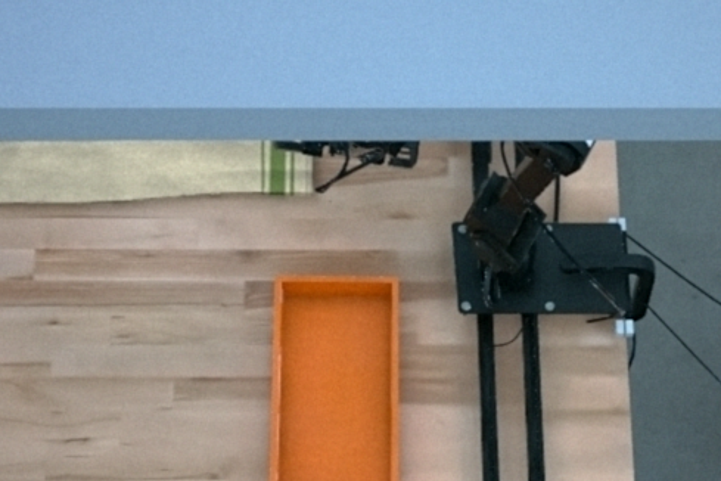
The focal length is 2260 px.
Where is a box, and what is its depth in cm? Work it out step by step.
Position in the image: (332, 416)
Edge pixels: (271, 401), (398, 401)
Apparent span = 398 - 271 = 127 px
True span ~ 15.2 cm
Depth = focal length * true span / apparent span = 2260 * 15.2 / 127 = 270.5 cm
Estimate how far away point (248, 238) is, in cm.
284.9
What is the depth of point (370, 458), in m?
2.727
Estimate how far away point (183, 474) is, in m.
2.712
